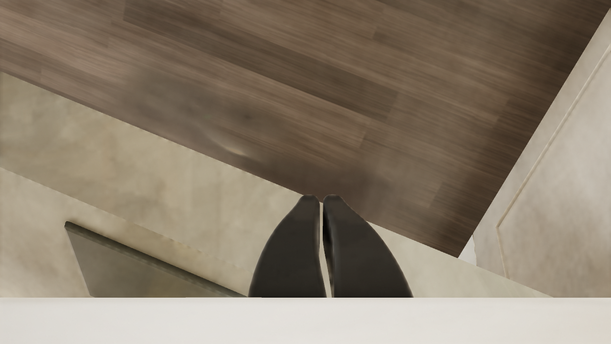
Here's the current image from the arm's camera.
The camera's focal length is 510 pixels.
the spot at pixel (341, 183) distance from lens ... 81.0 cm
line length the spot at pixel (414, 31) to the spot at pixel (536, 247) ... 33.3 cm
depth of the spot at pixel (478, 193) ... 76.6 cm
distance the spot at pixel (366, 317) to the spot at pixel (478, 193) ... 71.0 cm
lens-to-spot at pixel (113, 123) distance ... 29.1 cm
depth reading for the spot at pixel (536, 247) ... 49.3 cm
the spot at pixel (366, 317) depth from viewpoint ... 10.1 cm
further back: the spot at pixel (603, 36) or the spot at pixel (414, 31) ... The spot at pixel (414, 31)
